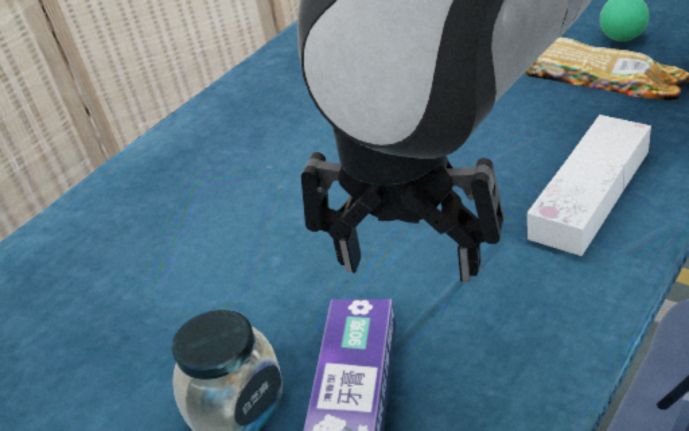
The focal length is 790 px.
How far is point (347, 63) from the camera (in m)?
0.338
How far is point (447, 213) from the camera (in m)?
0.575
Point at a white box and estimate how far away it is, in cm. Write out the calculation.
Position in the image: (596, 191)
Edge pixels: (562, 165), (617, 200)
Apparent size = sqrt((617 - 562)^2 + (200 - 165)^2) = 65 px
Actual size: about 6.7 cm
Depth = focal length * actual size / apparent size = 790 * 6.7 / 65 = 81.4 cm
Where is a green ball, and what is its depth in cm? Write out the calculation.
Position in the image: (625, 27)
Edge pixels: (600, 20), (648, 20)
Apparent size = 648 - 600 = 48 px
Actual size: about 6.1 cm
Depth = focal length * actual size / apparent size = 790 * 6.1 / 48 = 100.4 cm
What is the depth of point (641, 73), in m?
0.980
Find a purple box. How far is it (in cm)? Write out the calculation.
Position in the image: (362, 364)
Edge pixels: (317, 361), (391, 370)
Apparent size = sqrt((391 - 317)^2 + (370 - 361)^2) = 75 px
Actual size: about 6.9 cm
Depth = focal length * actual size / apparent size = 790 * 6.9 / 75 = 72.7 cm
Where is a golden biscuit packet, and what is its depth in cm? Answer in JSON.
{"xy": [582, 70], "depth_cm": 102.1}
